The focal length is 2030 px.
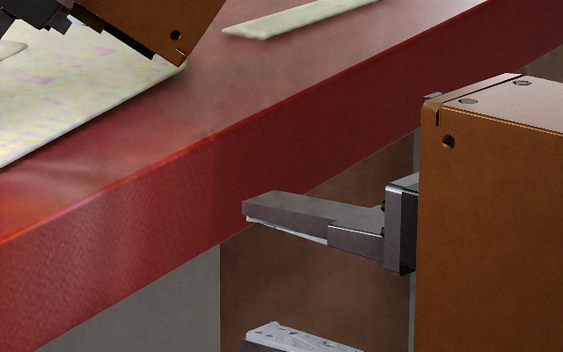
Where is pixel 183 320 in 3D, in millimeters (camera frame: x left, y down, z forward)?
(79, 117, 1645)

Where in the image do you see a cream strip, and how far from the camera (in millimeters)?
(298, 15), 1021 millimeters

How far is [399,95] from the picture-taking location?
0.984m

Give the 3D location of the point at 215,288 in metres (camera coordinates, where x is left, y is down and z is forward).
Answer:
(0.054, 0.093, 1.685)

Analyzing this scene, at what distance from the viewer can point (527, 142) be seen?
55.0cm

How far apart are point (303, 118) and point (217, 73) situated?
5.1 cm

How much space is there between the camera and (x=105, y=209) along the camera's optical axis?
2.517 feet

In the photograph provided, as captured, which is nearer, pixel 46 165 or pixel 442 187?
pixel 442 187

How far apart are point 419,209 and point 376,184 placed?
1.298 m

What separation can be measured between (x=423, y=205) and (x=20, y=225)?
19.8cm

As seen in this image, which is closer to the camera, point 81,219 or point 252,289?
point 81,219

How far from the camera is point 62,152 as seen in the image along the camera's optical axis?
0.809m

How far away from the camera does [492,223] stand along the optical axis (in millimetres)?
564

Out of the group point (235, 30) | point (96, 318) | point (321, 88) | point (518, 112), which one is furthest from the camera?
point (96, 318)

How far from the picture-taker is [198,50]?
965 millimetres

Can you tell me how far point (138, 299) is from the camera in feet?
5.173

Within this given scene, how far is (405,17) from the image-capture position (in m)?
1.031

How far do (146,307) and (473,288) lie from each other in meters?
1.030
